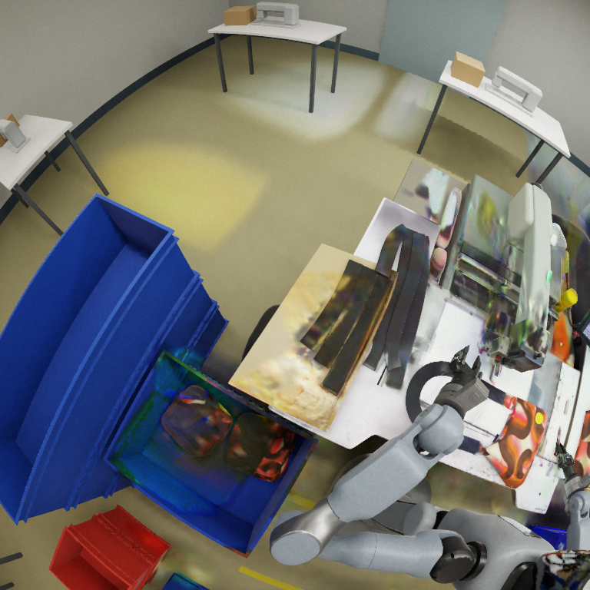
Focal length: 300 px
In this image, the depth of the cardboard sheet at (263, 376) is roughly 90 cm.
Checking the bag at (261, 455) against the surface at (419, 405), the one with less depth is the surface at (419, 405).
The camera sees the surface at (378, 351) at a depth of 93 cm.
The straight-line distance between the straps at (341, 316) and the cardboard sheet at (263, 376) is 32 cm.
